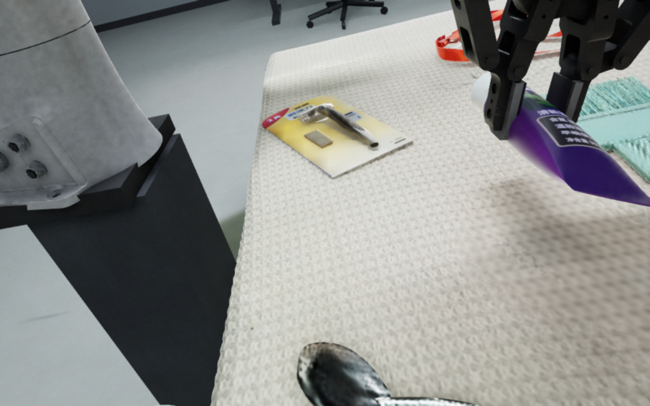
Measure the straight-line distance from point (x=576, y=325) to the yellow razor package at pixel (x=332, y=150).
about 272 mm
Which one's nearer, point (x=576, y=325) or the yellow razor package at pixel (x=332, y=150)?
point (x=576, y=325)
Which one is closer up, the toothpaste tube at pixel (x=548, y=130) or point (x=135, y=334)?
the toothpaste tube at pixel (x=548, y=130)
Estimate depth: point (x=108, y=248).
about 520 mm
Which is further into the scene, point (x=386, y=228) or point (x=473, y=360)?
point (x=386, y=228)
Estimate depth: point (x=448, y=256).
about 314 mm
